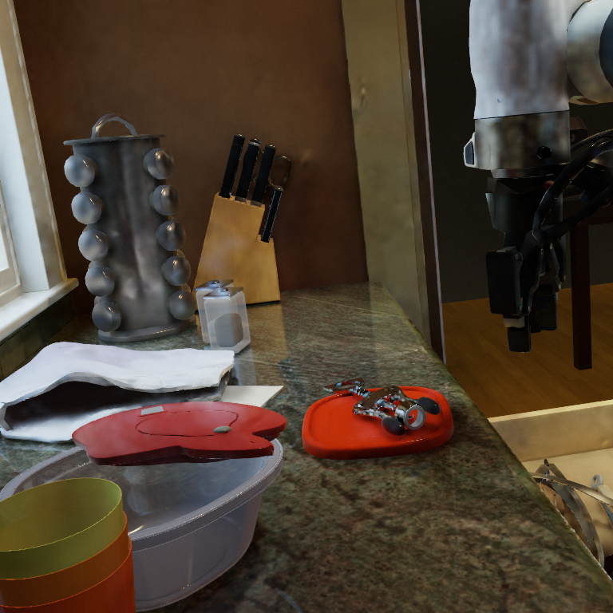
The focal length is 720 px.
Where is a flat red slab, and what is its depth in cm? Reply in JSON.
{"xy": [219, 436], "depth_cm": 52.3}
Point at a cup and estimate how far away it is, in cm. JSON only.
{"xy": [101, 563], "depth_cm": 38.4}
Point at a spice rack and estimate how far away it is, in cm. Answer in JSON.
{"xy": [137, 281], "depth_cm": 121.7}
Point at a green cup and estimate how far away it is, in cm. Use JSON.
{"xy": [32, 540], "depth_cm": 42.6}
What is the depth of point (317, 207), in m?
1.519
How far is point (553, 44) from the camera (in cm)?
62.9
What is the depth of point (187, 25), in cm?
140.0
